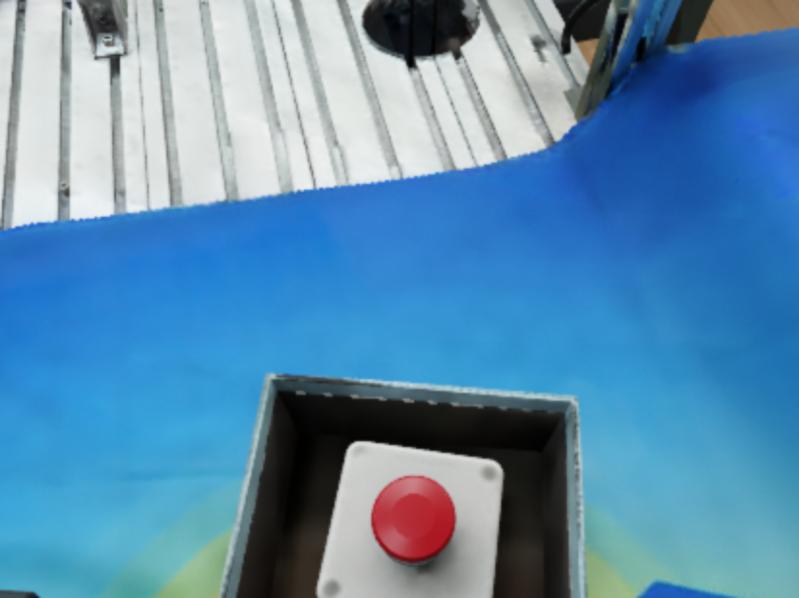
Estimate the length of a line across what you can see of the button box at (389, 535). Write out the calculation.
Real size ~ 7.0 cm
Opposite edges: (331, 527), (496, 552)
Apparent size = sqrt((496 - 331)**2 + (552 - 527)**2) = 167 px
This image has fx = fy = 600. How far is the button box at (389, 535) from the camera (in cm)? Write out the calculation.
Depth = focal length * real size / apparent size = 600 * 7.0 / 167 = 25.1 cm
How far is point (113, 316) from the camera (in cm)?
39.1
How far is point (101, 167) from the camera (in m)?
0.451
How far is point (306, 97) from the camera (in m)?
0.481
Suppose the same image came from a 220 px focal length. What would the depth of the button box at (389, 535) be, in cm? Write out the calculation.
Depth = focal length * real size / apparent size = 220 * 7.0 / 167 = 9.2 cm
